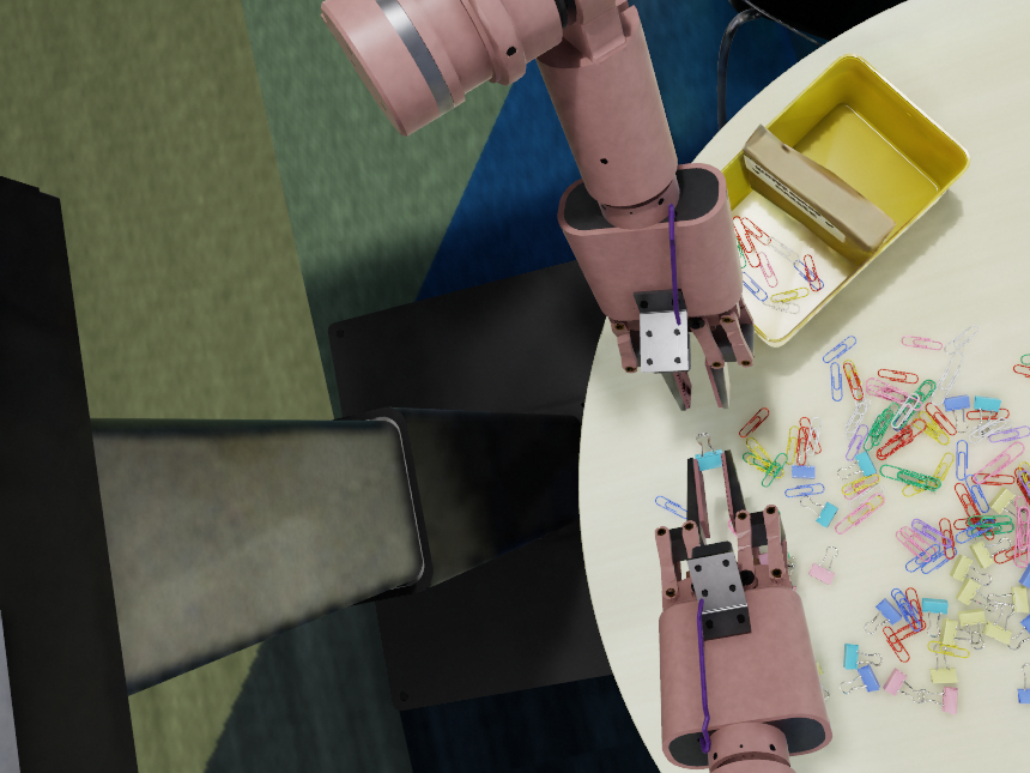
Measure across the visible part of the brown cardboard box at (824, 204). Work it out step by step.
Physical size ≈ 12.9 cm
Edges: (743, 143), (880, 246)
Apparent size = sqrt((880 - 743)^2 + (246 - 143)^2) = 171 px
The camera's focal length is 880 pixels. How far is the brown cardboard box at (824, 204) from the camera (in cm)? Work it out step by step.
Distance = focal length * physical size / apparent size = 880 * 12.9 / 171 = 66.4 cm
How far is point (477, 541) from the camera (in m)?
0.753
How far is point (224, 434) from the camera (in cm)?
46.8
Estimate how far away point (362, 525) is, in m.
0.587
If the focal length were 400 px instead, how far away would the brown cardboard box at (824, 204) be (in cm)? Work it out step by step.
Distance = focal length * physical size / apparent size = 400 * 12.9 / 171 = 30.2 cm
